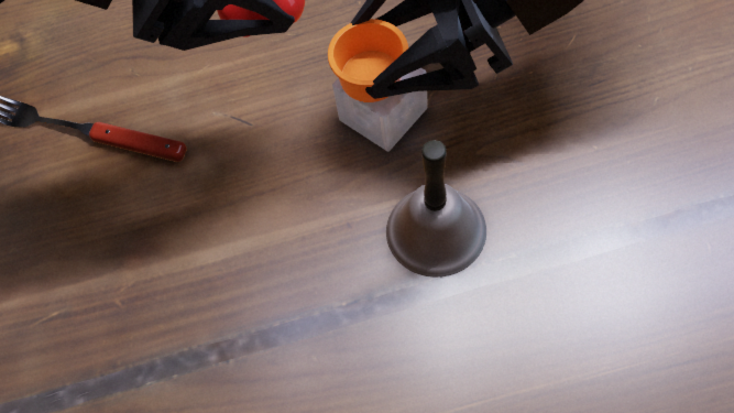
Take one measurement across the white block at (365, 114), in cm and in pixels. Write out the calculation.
Actual span ≈ 6.4 cm
Edge pixels: (338, 111), (414, 122)
Apparent span = √((414 - 338)² + (122 - 111)²) = 77 px
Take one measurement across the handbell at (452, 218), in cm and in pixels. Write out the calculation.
Actual span ≈ 7.1 cm
Edge pixels: (405, 196), (486, 235)
Apparent span = √((486 - 405)² + (235 - 196)²) = 90 px
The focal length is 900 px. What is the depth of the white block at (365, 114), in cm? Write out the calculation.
Distance = focal length · actual span / apparent span = 900 · 6.4 / 77 = 74.8 cm
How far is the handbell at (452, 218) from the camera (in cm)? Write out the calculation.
Distance = focal length · actual span / apparent span = 900 · 7.1 / 90 = 71.0 cm
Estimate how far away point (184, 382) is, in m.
0.673
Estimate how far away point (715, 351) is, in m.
0.640
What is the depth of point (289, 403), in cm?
65.7
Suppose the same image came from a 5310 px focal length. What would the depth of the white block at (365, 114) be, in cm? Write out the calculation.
Distance = focal length · actual span / apparent span = 5310 · 6.4 / 77 = 441.4 cm
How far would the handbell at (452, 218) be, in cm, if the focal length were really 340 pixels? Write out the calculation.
Distance = focal length · actual span / apparent span = 340 · 7.1 / 90 = 26.8 cm
